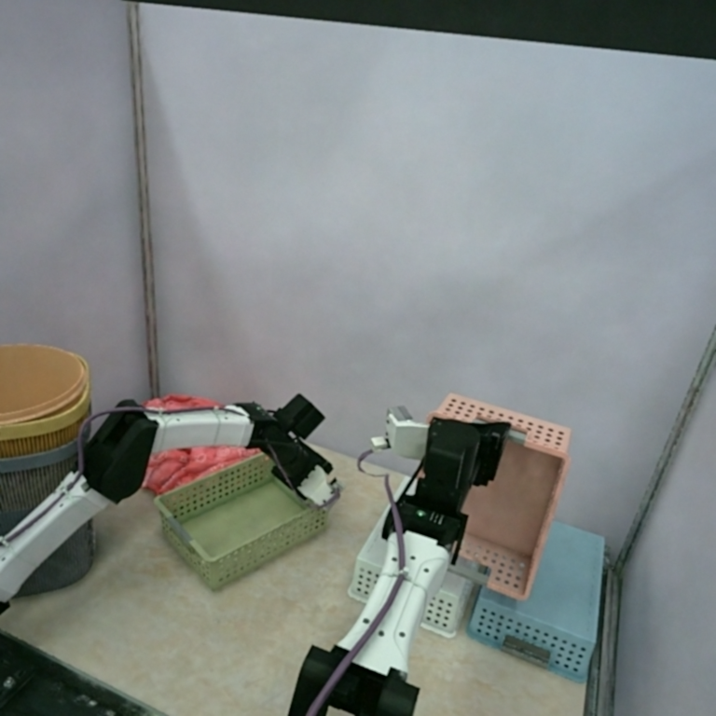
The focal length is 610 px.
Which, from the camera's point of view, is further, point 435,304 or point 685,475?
point 435,304

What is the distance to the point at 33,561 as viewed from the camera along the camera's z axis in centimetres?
88.6

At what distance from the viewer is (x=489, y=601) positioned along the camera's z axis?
1.025m

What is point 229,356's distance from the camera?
5.062 feet

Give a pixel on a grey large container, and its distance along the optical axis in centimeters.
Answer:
[34,462], 90.9 centimeters

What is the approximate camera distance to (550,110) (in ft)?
3.462

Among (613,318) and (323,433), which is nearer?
(613,318)

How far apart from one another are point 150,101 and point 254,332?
22.08 inches

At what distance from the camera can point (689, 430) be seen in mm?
1127

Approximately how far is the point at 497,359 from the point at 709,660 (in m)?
0.670

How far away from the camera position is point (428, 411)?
137.6 centimetres

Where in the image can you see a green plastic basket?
[245, 516]

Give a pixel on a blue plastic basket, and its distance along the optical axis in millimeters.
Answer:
(553,598), 1046 millimeters

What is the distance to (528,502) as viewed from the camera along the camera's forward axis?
98.5 centimetres

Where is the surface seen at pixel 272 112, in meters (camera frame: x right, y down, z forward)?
(-0.173, -0.499, 1.249)

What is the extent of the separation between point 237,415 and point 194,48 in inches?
30.78

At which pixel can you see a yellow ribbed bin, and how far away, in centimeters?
[67, 419], 91.8 centimeters

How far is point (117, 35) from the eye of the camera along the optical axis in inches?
50.16

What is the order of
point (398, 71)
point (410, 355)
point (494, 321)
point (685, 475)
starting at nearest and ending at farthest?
point (685, 475) → point (398, 71) → point (494, 321) → point (410, 355)

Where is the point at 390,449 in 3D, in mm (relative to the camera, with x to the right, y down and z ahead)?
(76, 218, 1456)

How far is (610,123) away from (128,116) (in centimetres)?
99.6
